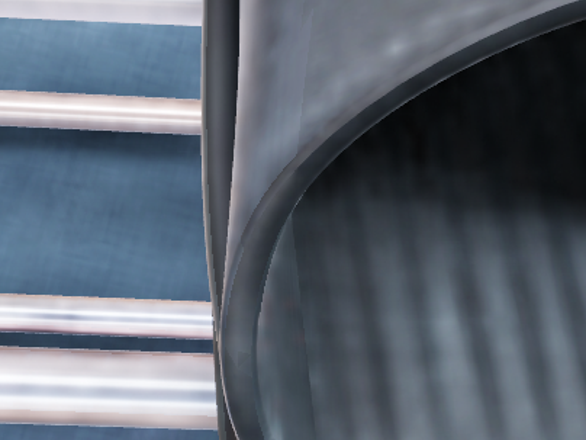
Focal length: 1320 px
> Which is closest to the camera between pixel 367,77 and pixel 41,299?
pixel 367,77
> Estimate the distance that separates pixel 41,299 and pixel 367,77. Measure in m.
0.235 meters
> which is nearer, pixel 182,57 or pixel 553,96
pixel 553,96
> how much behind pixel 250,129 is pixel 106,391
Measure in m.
0.041 meters
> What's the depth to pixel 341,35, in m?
0.117 meters
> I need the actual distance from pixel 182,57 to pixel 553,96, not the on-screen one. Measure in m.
0.239 meters
